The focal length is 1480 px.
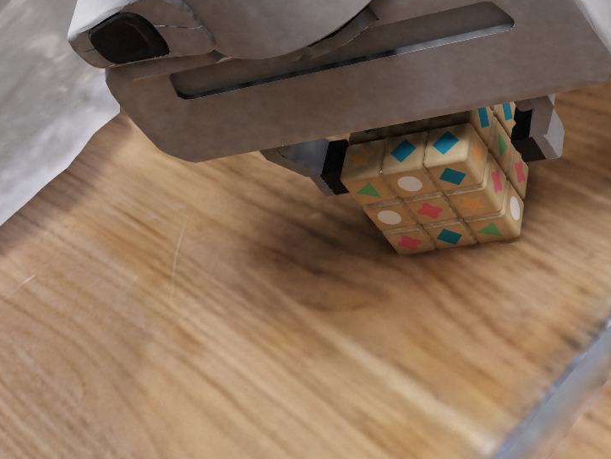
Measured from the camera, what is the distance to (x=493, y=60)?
1.739 ft

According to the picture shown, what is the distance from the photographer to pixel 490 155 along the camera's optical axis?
590 millimetres

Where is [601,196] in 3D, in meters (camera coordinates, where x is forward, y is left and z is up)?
(0.597, -0.119, 0.013)

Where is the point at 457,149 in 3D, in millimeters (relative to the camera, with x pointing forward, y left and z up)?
(572, -59, 31)

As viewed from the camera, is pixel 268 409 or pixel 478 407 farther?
pixel 268 409

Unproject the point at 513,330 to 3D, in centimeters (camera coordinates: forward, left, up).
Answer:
(58.0, -8.1, -4.0)

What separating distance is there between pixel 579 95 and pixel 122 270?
23.6 centimetres

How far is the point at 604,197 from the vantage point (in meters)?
0.596

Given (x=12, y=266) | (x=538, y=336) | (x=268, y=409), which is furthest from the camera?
(x=12, y=266)

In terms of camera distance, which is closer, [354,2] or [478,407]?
[354,2]

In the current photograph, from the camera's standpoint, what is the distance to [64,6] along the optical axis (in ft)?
2.907

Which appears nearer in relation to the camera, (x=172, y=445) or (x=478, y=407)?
(x=478, y=407)

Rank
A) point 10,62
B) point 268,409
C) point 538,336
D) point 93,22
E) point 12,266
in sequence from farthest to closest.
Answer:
point 10,62 → point 12,266 → point 268,409 → point 538,336 → point 93,22

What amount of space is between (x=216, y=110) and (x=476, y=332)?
135 mm

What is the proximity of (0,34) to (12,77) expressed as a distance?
0.049 meters

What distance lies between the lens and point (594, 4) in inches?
19.91

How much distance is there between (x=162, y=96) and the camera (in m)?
0.584

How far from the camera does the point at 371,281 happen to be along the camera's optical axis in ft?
2.078

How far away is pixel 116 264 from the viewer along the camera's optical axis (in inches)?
28.52

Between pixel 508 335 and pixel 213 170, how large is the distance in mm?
207

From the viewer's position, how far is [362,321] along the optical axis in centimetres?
62.2

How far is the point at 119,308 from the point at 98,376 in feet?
0.121

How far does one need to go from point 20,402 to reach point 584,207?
281mm
